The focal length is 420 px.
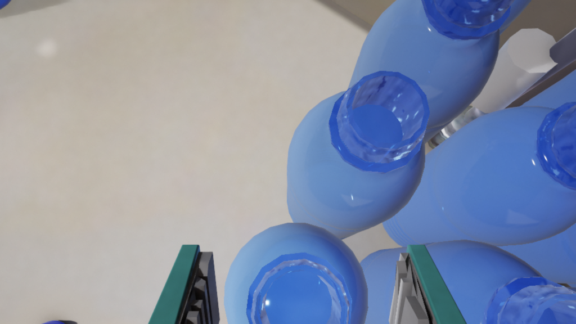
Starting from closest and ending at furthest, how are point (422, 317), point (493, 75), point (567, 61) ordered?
point (422, 317)
point (567, 61)
point (493, 75)

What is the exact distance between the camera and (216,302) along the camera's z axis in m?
0.104

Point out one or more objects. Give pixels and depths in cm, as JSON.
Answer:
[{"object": "blue water bottle", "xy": [350, 178], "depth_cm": 14.7}]

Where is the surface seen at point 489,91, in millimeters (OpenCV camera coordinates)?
(101, -35, 208)

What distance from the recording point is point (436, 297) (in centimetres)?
8.4

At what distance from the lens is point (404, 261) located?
3.67 inches

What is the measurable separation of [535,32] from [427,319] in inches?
6.39

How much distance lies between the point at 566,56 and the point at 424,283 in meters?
0.144

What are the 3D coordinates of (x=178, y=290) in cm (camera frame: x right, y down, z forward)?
(-2.3, 2.6, 8.5)

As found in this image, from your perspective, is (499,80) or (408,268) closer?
(408,268)

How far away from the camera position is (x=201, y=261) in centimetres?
9.3

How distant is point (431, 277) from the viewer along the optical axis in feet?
0.291

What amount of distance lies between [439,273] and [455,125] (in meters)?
0.198

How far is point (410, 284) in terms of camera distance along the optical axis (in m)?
0.088

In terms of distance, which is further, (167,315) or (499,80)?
(499,80)

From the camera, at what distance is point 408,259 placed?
9.5 cm

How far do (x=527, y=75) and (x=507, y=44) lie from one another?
16 millimetres

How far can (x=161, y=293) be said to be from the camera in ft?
0.278
